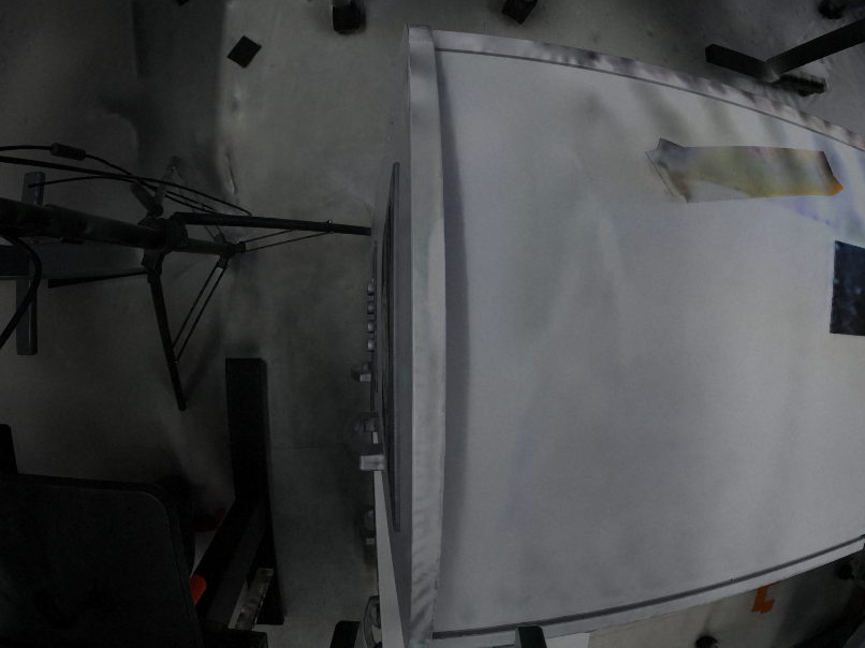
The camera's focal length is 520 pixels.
**Question:** Does the TCP fall short of the spot at (688, 495) after 20 cm along its heading? True or false?
**Answer:** false

**Question:** How far ahead along the tool axis is the spot at (660, 359) from the TCP? In centimetres, please. A rough figure will do.
**Answer:** 9 cm

**Question:** Should you shift left or right to be lined up with the spot at (688, 495)?
**Answer:** right

**Question:** Tell me which way, left or right, the TCP should go for the spot at (510, 602).
**Answer:** right

**Question:** If the end effector travels 3 cm straight along where it's pointed, does it stop short of the spot at (510, 602)? True or false?
**Answer:** true

